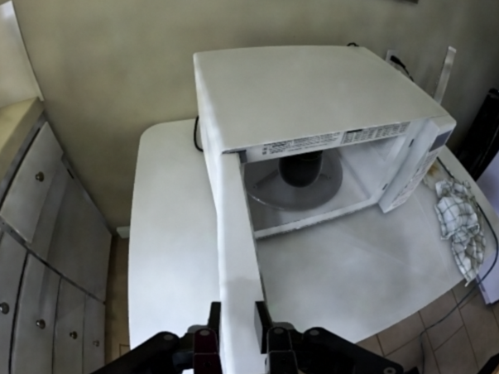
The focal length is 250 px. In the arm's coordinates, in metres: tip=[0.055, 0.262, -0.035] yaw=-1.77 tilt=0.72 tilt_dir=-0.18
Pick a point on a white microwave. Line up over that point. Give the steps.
White microwave: pixel (398, 127)
Going straight down, the gripper lands at: (237, 321)
Offset right in the image ≈ 0.305 m
Offset up in the image ≈ 0.283 m
Image right, in the arm's axes = (cos(yaw), sin(yaw)) = (cos(-1.77), sin(-1.77)) = (-0.198, -0.980)
Image up, in the arm's axes = (-sin(yaw), cos(yaw)) = (0.980, -0.198)
Move = offset right * image right + offset up * image up = 0.305 * (-0.198, -0.980) + 0.283 * (0.980, -0.198) = (0.217, -0.355) m
Goal = tip + move = (0.055, 0.262) + (0.217, -0.355) = (0.272, -0.093) m
Length of the move = sqrt(0.217^2 + (-0.355)^2) = 0.416 m
Lined up already (within 0.02 m)? 0.416 >= 0.02, so no
